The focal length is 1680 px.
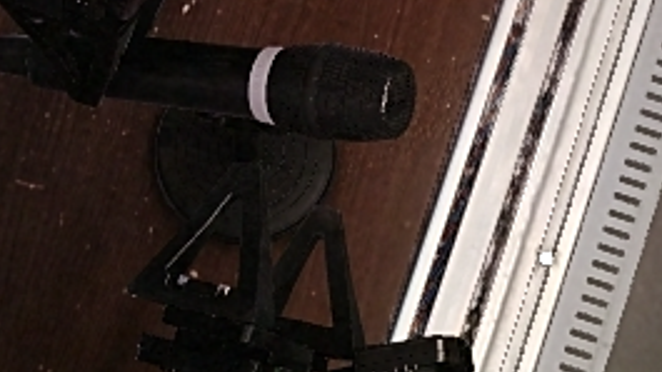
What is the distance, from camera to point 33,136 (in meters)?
1.049

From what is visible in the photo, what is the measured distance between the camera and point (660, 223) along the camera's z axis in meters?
1.059

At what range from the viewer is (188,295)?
2.464 ft

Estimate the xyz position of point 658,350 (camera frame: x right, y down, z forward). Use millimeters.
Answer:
(199, 101, 1048)

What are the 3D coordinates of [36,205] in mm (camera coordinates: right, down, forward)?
(-185, 13, 1043)

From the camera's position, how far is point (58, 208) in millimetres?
1044

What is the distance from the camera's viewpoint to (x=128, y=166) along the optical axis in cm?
105.0

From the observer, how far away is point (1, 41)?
0.852 m

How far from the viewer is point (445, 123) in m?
1.064

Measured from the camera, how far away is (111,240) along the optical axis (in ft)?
3.421

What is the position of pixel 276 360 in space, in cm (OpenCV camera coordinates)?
(-2.5, 7.9, 76.0)

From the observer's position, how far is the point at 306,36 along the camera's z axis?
106.8cm
